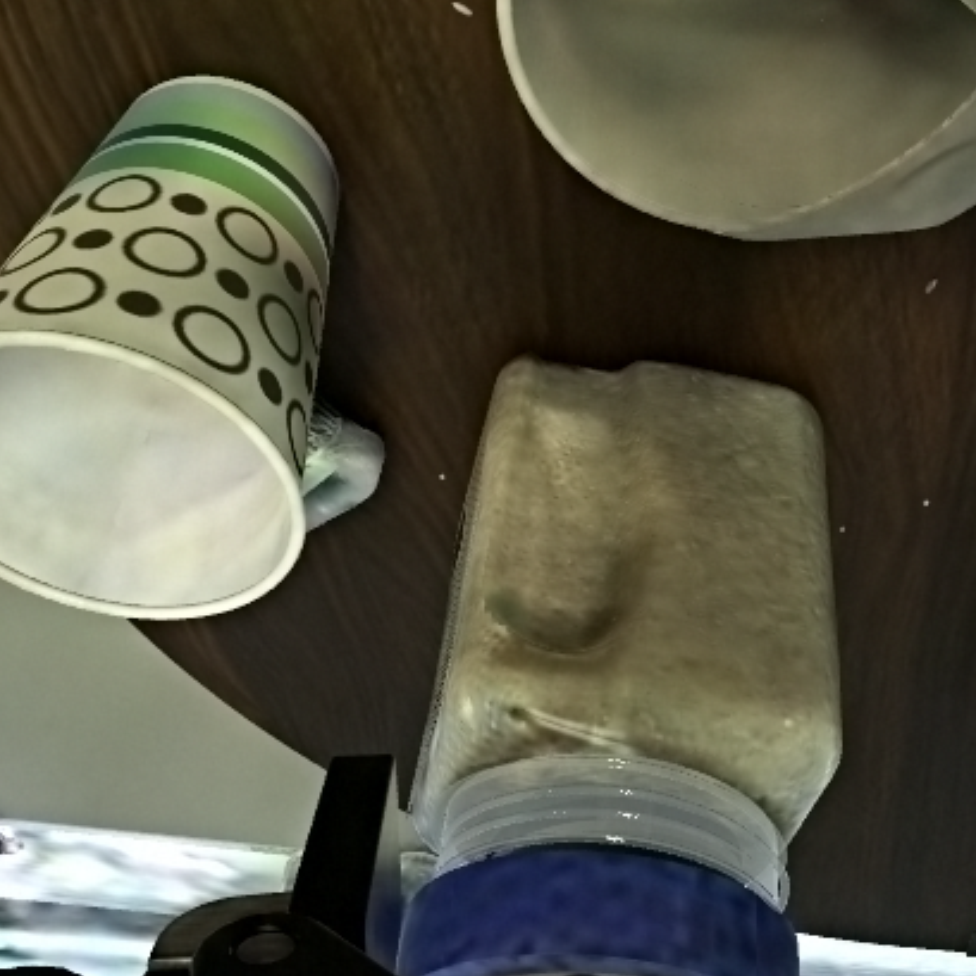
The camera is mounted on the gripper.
**In the gripper's camera frame: up or down to point at the patterned cup at column 173, row 242? Return JSON.**
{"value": "up"}

**In which lateral direction, left or right, does the blue ring at column 550, row 917 sit relative to the gripper? Return JSON.**
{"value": "left"}

**In a straight line, how far is the clear jar at column 576, row 519 from the fingertips (cm)? Return JSON.**
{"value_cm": 19.3}

**quick check: the patterned cup at column 173, row 242 left or right of the tool tip
Return JSON.**
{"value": "left"}

**What's the vertical misalignment between the gripper heading and the blue ring at column 550, row 917, seen in the wrist cam (cm)? Return JSON. Count up as positive.**
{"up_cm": -8.3}

**Lining up with the spot at pixel column 480, row 175 — what's the left/right and up/down move for the gripper (cm)? Return JSON. Positive means right and up.**
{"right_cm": -3.4, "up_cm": 7.3}

**How far forward is the blue ring at column 550, row 917, measured from the fingertips along where the gripper points (cm)? Return JSON.**
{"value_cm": 10.6}

